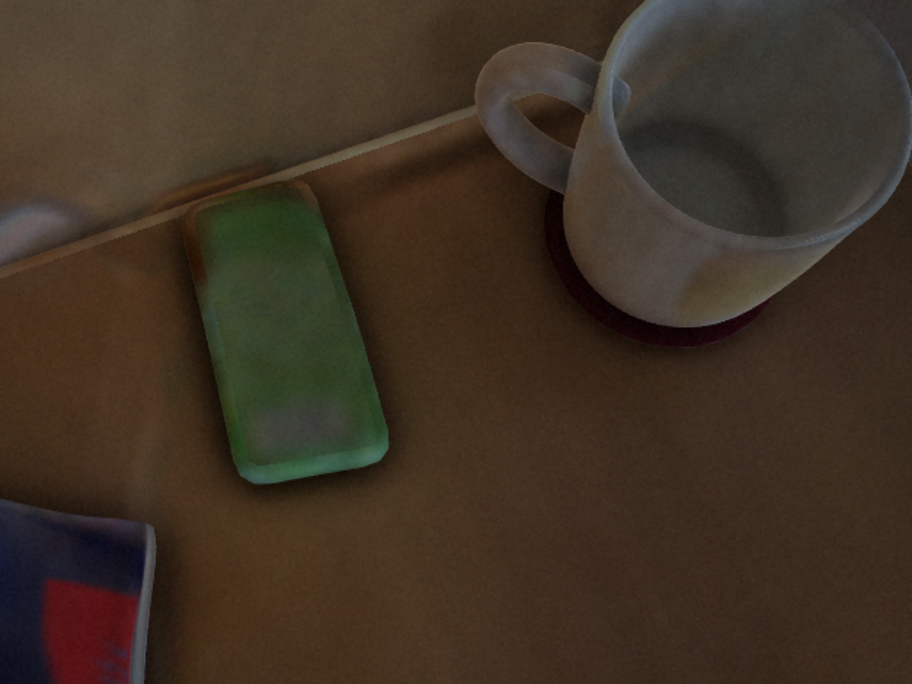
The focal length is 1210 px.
will need to grip the green rounded block at 325,390, how wide is it
Reply in plain English.
Answer:
Roughly 0.047 metres.
What is the longest dimension of the green rounded block at 325,390? Reply in plain English.
Answer:
Around 0.098 metres, longest side.
What distance separates the green rounded block at 325,390 from the camera? Reply in plain English.
Answer:
Approximately 0.376 metres.
